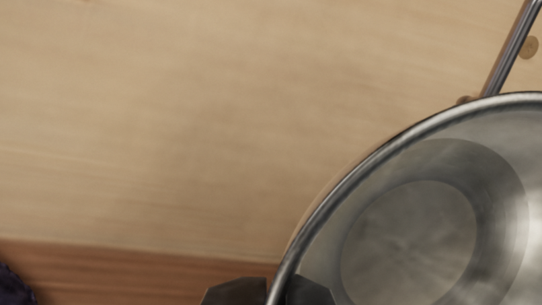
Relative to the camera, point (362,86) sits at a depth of 20.7 cm.
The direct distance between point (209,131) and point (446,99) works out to 6.9 cm.
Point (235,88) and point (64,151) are 4.3 cm apart.
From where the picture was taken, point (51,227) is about 19.0 cm away.
